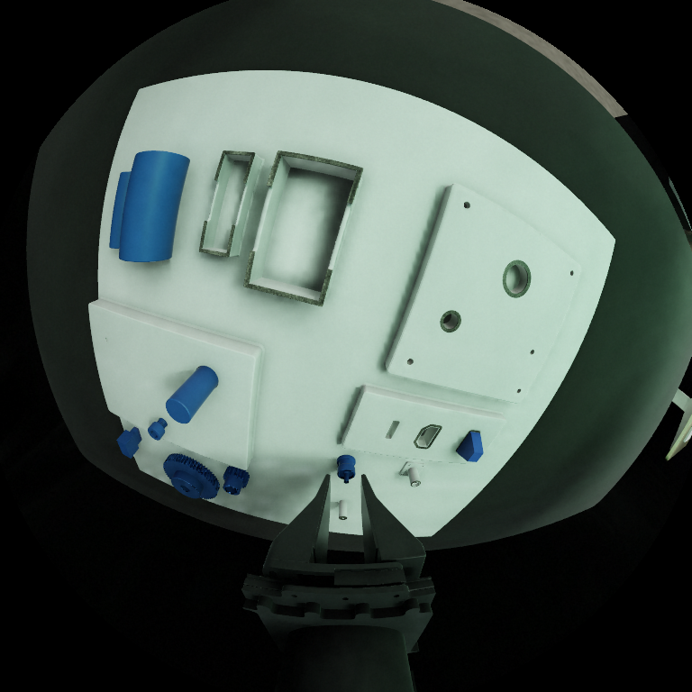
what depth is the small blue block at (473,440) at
6.1in

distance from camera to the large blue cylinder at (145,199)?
3.1in

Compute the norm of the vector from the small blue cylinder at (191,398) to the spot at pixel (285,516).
7.7in

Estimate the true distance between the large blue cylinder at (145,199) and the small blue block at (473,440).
9.6in

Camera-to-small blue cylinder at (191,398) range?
4.3in

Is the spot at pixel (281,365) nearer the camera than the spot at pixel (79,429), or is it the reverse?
the spot at pixel (281,365)

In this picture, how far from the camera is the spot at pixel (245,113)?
3.5in

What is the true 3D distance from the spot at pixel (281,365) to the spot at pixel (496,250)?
5.5in

